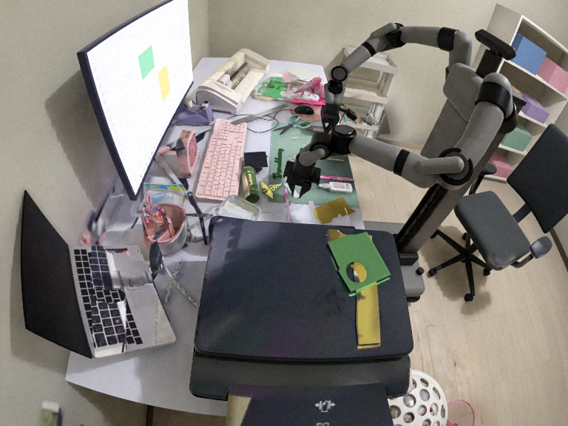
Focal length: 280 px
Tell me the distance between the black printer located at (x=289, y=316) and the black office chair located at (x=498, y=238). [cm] 143.4 cm
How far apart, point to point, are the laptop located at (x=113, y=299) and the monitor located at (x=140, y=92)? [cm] 51.1 cm
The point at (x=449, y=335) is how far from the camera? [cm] 135.5 cm
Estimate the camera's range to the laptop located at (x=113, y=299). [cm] 51.9 cm
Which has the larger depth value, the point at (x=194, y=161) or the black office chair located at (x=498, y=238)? the black office chair located at (x=498, y=238)
